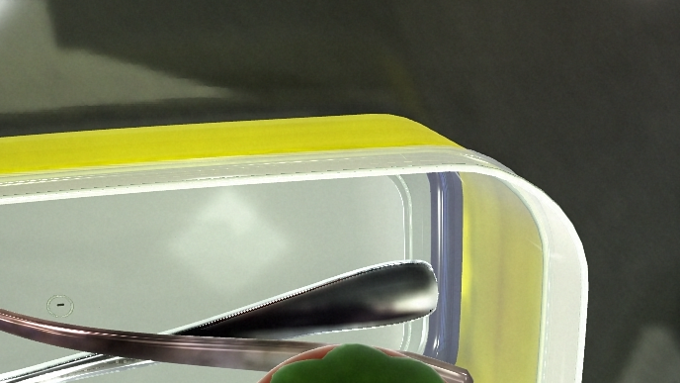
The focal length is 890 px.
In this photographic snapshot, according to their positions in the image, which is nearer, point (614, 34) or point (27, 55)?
point (27, 55)

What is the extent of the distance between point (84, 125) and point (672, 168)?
0.164 metres

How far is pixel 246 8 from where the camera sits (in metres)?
0.221

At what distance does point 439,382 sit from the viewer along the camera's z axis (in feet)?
0.482

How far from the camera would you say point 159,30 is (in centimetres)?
21.9

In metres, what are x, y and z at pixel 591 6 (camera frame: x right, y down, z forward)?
(0.066, -0.049, 0.236)

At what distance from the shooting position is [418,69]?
23.4cm

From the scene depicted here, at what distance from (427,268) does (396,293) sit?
1.1 centimetres

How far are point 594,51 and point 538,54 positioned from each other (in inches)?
0.63

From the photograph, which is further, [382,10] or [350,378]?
[382,10]

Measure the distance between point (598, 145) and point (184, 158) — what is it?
12.6 cm

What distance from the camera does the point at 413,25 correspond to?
230mm

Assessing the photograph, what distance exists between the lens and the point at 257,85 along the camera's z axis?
22.8 cm

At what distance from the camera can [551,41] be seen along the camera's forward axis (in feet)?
0.779

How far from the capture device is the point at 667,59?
0.245 meters

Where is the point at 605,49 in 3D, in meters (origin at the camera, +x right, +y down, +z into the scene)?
(0.072, -0.038, 0.241)

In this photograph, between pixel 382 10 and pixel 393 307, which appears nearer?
pixel 382 10
